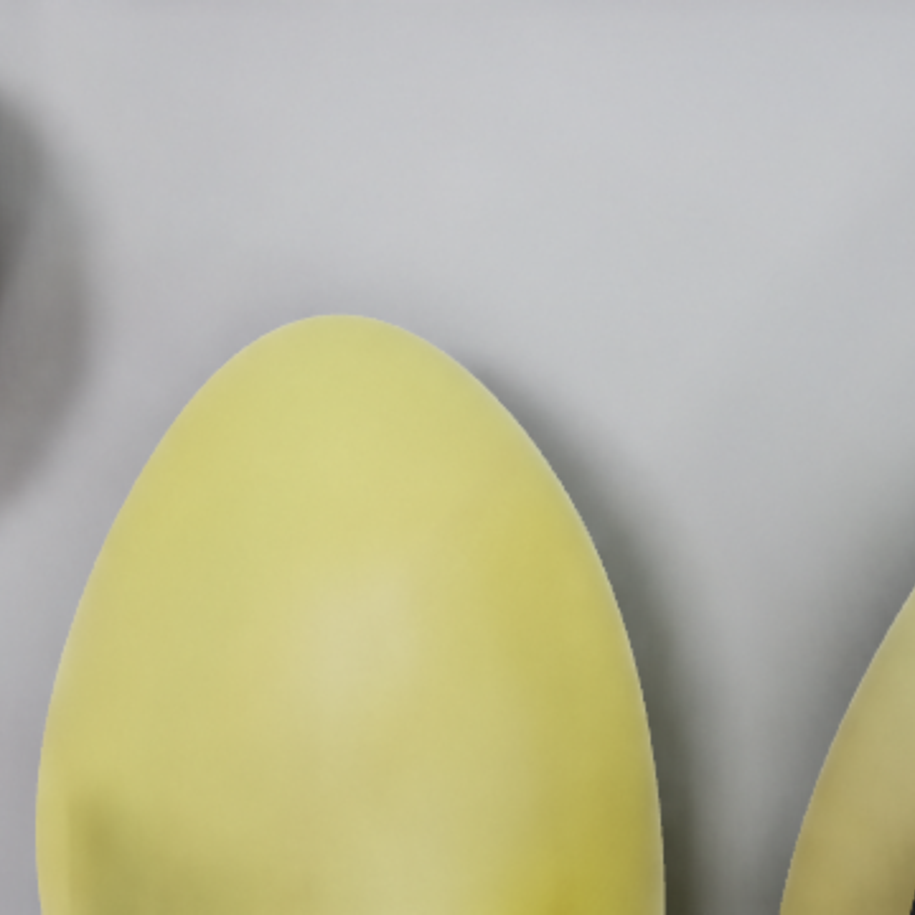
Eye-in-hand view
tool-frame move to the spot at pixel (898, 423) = Right: 6.7 cm; up: 1.6 cm; forward: 6.2 cm.
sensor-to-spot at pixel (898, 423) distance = 15.6 cm.
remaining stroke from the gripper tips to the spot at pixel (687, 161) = 8.4 cm.
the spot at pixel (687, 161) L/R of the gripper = Right.
